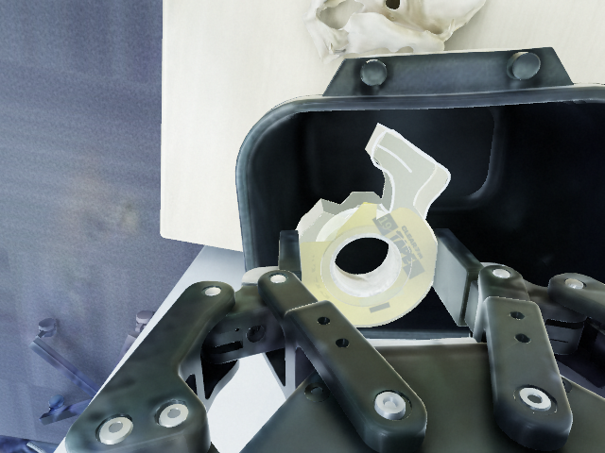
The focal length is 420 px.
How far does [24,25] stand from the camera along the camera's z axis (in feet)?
3.75

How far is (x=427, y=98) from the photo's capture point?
0.592 ft

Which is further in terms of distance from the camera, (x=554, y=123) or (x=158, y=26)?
(x=158, y=26)

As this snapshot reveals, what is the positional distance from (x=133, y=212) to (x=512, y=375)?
54.21 inches

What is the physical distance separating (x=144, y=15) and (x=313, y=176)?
3.237ft

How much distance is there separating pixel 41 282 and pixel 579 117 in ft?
5.44

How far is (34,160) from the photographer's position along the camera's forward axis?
1296 millimetres

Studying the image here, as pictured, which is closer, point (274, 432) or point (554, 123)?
point (274, 432)

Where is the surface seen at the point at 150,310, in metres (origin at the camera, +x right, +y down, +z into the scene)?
(-0.528, 0.294, 1.477)

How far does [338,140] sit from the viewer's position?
1.148ft

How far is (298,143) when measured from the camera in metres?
0.35

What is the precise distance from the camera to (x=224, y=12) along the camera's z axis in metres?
0.32

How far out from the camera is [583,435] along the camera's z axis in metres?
0.08

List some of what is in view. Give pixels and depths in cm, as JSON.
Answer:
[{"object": "small yellow tape roll", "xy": [424, 179], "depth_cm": 14.9}]

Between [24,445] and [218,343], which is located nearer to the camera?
[218,343]

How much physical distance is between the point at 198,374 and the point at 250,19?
0.29 metres

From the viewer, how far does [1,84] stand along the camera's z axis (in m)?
1.21

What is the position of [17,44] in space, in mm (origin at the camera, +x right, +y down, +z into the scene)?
(-780, -498, 1163)
